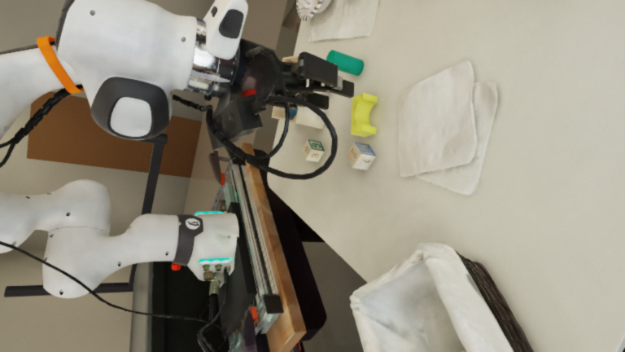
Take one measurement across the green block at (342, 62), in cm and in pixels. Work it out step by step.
True size ≈ 6.6 cm
Endpoints: (326, 57), (362, 69)
Apparent size = √((362 − 326)² + (69 − 57)²) = 38 px
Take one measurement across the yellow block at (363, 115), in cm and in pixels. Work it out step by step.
True size ≈ 6.8 cm
Endpoints: (363, 136), (364, 92)
Apparent size = √((364 − 363)² + (136 − 92)²) = 44 px
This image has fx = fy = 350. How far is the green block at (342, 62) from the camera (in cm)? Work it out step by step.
Depth = focal length × true size ÷ apparent size = 350 × 6.6 ÷ 38 = 60.8 cm
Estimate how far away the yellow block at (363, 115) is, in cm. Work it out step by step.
Depth = focal length × true size ÷ apparent size = 350 × 6.8 ÷ 44 = 54.1 cm
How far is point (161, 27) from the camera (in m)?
0.373
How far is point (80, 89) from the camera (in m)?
0.521
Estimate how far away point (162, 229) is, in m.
0.792
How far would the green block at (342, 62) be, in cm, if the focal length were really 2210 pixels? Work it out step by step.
Depth = focal length × true size ÷ apparent size = 2210 × 6.6 ÷ 38 = 383.8 cm
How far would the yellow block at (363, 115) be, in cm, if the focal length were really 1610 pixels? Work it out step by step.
Depth = focal length × true size ÷ apparent size = 1610 × 6.8 ÷ 44 = 248.8 cm
